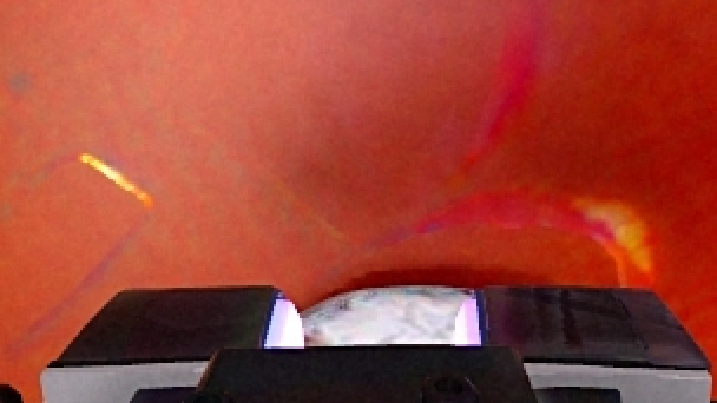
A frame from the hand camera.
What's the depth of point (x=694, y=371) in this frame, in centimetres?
about 10 centimetres
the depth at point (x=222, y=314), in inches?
about 5 inches
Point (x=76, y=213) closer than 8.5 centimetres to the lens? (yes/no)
no
